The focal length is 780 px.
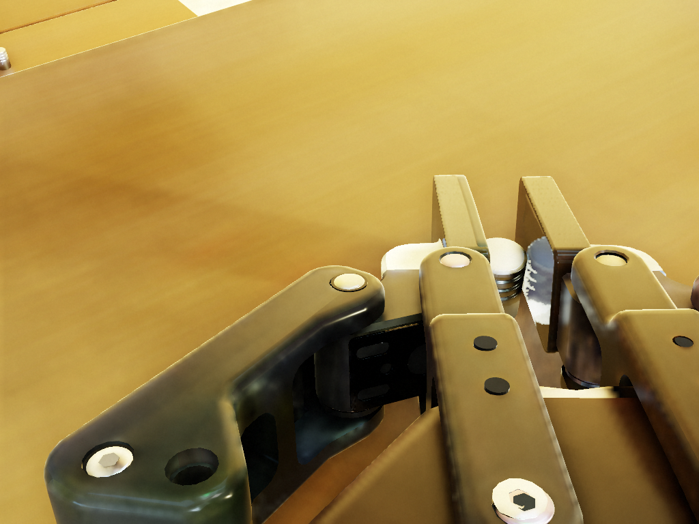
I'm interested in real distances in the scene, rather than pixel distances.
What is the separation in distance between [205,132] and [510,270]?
106mm

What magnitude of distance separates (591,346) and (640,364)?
33 millimetres

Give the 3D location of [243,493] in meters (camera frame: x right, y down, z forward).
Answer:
(-0.012, 0.026, 0.087)

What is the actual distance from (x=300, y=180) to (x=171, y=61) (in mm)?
78

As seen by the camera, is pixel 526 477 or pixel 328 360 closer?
pixel 526 477

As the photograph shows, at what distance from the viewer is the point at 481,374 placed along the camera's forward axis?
0.307ft

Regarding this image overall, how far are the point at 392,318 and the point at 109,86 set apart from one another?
157 millimetres

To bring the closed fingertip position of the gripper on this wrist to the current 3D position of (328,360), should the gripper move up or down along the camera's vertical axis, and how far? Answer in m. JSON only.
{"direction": "down", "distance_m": 0.023}

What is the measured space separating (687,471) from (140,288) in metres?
0.127

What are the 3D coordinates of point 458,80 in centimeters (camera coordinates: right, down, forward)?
(3.4, -5.6, 24.0)

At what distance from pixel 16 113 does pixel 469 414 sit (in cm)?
19.2

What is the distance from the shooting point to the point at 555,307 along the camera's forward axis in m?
0.139

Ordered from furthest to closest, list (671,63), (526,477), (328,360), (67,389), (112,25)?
(112,25), (671,63), (67,389), (328,360), (526,477)

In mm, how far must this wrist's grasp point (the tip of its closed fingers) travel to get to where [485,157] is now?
43

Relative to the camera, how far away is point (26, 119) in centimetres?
22.8

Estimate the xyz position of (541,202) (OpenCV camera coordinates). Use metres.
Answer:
(0.038, -0.012, 0.154)

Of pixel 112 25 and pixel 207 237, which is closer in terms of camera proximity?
pixel 207 237

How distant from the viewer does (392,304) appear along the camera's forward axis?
0.126 metres

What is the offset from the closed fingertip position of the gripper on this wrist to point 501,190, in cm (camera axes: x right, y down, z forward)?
(0.8, -1.1, 2.7)

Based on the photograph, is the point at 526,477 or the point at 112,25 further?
the point at 112,25

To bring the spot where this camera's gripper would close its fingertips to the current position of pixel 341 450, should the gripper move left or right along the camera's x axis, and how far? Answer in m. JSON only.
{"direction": "left", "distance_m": 0.032}

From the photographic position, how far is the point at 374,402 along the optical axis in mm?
126

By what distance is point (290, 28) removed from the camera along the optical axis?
26.6 centimetres

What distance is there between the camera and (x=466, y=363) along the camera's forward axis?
9.6 centimetres

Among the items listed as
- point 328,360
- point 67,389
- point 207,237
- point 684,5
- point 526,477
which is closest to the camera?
point 526,477

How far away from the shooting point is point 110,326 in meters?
0.168

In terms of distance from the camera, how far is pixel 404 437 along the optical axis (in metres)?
0.095
